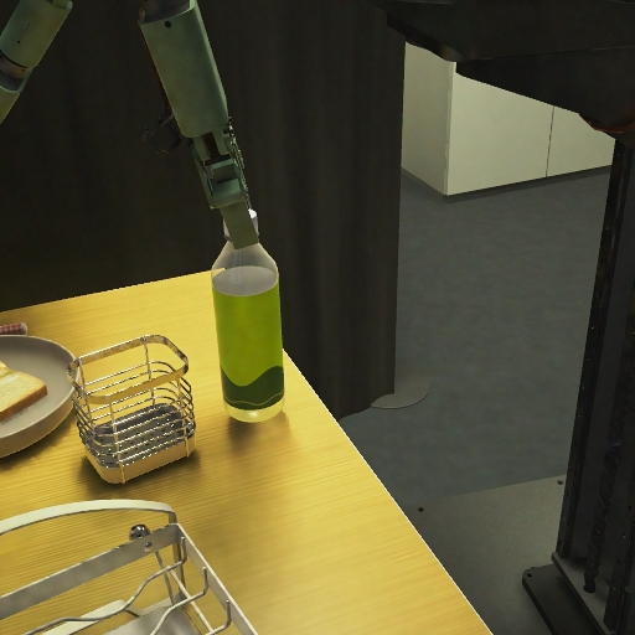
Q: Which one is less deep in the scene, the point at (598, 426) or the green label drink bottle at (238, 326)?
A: The green label drink bottle at (238, 326)
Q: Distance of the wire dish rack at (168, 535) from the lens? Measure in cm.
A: About 63.2 centimetres
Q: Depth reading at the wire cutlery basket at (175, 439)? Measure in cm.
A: About 81.1 centimetres
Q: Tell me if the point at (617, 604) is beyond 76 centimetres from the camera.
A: Yes
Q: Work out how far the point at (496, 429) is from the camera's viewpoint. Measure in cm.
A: About 207.5 centimetres
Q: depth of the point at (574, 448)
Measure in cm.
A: About 103.9 centimetres
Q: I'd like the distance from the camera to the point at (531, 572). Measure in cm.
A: About 115.8 centimetres
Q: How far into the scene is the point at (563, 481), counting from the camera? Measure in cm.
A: About 133.8 centimetres
